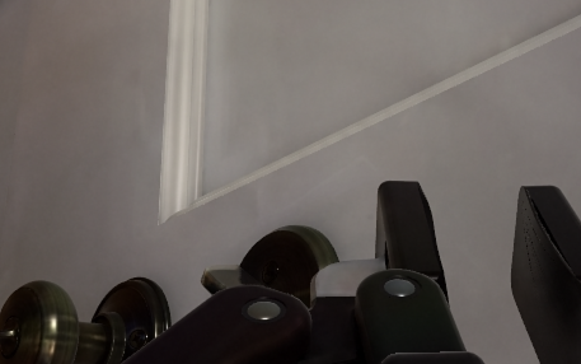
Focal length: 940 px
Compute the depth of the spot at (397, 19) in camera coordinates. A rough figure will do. roughly 0.38 m
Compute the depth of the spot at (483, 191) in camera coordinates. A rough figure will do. roughly 0.31 m
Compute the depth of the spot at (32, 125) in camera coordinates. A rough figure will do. roughly 0.61 m
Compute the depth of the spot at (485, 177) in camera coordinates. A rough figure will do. roughly 0.31 m
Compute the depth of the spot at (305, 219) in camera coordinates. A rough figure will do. roughly 0.37 m
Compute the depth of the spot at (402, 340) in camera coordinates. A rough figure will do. roughly 0.11 m
